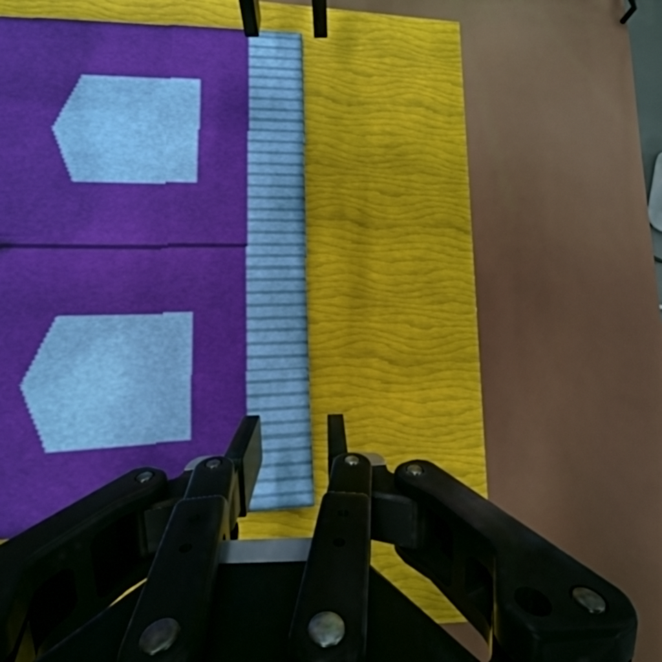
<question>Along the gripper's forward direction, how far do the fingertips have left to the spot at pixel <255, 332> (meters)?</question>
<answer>Roughly 0.048 m</answer>
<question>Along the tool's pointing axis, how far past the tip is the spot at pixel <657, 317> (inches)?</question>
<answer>Roughly 6.2 in</answer>
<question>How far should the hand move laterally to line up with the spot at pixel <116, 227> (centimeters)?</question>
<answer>9.9 cm left</answer>
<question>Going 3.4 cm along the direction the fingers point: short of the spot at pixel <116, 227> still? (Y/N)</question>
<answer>Y</answer>
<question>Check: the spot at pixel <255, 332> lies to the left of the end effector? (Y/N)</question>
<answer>Y</answer>
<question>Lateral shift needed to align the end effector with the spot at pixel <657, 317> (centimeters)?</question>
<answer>29.2 cm right</answer>
